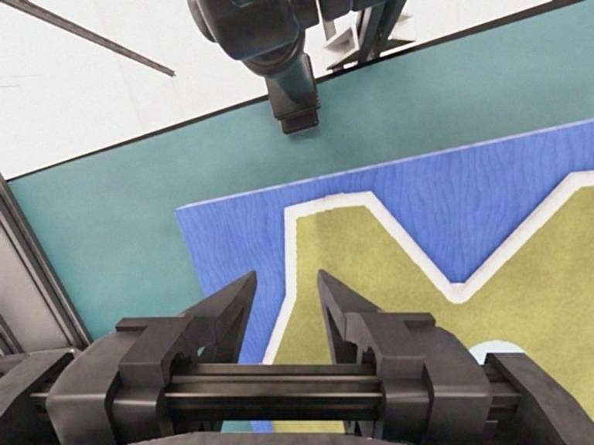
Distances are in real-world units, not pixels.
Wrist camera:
Straight-line distance, the spot at pixel (335, 311) to the spot at pixel (120, 304): 33.8 centimeters.
The vector from the spot at pixel (542, 75) to the board located at (233, 242) has a length of 26.9 centimeters.
From the viewpoint of this photo, the board located at (233, 242) is 19.0 centimeters away.
